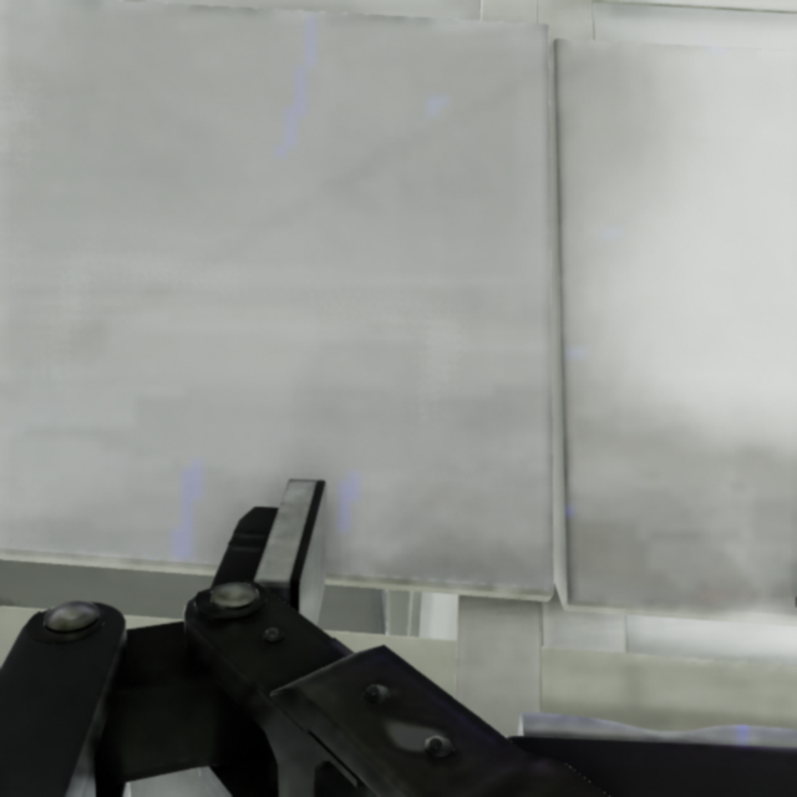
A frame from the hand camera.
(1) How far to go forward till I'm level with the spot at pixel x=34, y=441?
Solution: 1.2 cm
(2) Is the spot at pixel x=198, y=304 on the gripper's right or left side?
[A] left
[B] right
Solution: [A]
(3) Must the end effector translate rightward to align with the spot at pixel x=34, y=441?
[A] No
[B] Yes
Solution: [A]
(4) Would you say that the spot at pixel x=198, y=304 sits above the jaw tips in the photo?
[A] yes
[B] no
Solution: [A]
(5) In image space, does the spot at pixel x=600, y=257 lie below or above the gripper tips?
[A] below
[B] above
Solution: [B]
